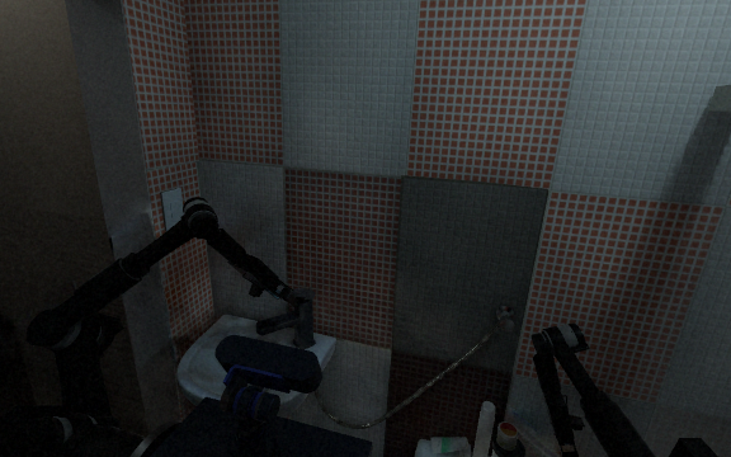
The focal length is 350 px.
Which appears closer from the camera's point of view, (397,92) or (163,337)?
(397,92)

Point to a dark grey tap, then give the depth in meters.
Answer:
(270, 325), 1.047 meters

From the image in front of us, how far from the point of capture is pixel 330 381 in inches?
49.37

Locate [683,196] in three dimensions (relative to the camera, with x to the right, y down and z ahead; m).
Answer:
(0.740, -0.076, 0.804)

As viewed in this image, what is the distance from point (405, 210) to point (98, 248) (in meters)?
1.198

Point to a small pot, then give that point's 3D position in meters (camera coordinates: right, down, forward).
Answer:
[504,441], at (0.406, 0.619, 1.038)

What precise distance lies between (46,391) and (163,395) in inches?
40.98

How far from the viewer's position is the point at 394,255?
3.434 ft

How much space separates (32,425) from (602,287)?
121.0cm

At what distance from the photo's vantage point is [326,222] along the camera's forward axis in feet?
3.531

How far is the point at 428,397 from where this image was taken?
1.163 m

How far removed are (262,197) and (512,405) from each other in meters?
1.007

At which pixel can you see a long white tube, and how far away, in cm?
(481, 456), 110.9 cm

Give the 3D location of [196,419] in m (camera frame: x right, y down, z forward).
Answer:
(-0.276, 0.310, 0.587)

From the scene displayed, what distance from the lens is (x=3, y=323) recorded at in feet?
5.530

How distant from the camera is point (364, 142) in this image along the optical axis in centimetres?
97.0

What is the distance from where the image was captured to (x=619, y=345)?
0.946 metres

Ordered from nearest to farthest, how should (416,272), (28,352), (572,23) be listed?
(572,23) → (416,272) → (28,352)

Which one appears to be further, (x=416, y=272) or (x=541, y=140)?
(x=416, y=272)

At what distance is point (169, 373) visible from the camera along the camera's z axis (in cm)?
117.4
